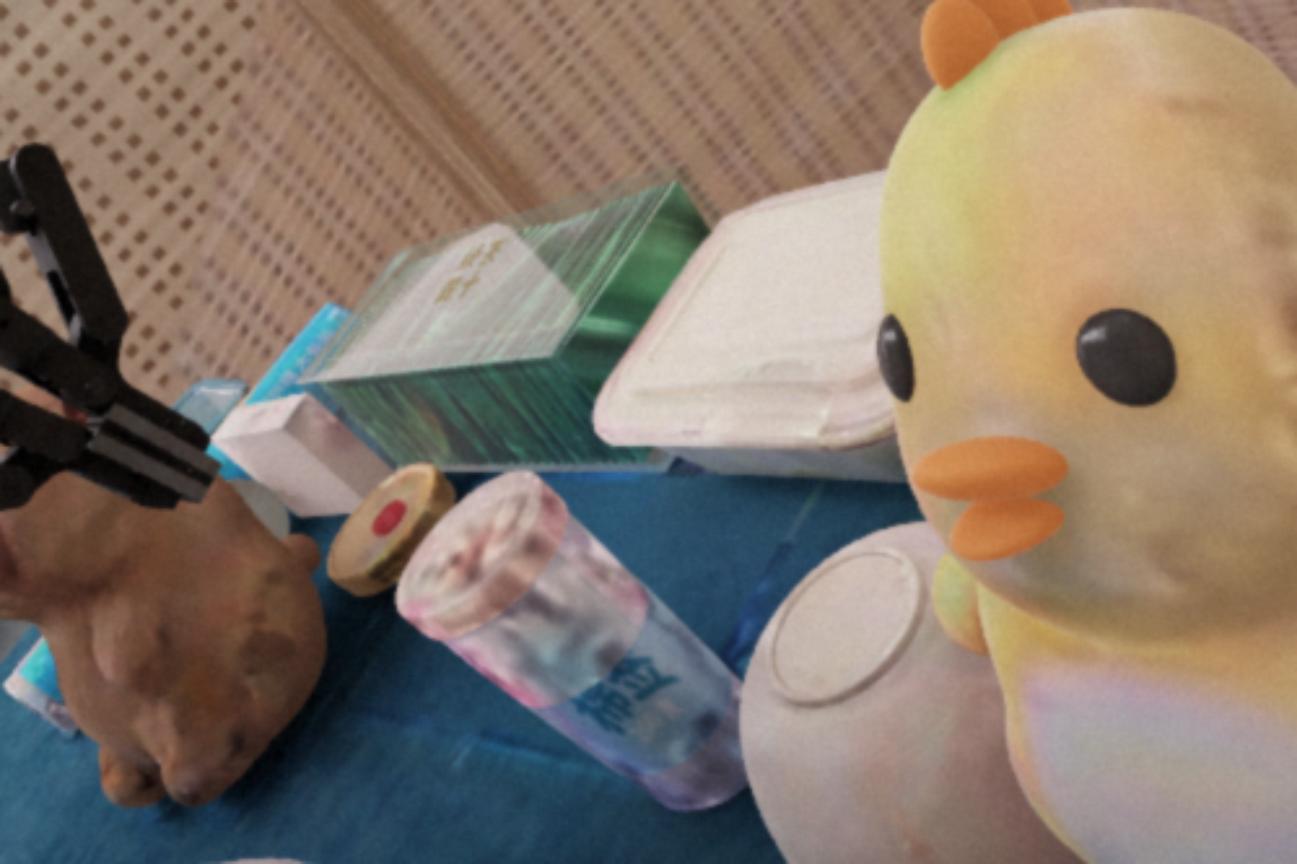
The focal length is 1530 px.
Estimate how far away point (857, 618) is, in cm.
39.4
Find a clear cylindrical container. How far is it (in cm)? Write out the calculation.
Position in the image: (587, 678)
Edges: (570, 739), (682, 622)
Size in pixels = √((682 - 570)² + (739 - 622)²) = 162 px
Real size ≈ 4.8 cm
Distance from the camera = focal length · real size / size in pixels = 1530 · 4.8 / 162 = 45.3 cm
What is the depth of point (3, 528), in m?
0.647
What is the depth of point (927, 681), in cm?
36.9
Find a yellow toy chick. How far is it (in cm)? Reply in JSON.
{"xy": [1186, 522], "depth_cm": 23.5}
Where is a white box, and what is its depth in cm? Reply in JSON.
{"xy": [252, 437], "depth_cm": 81.2}
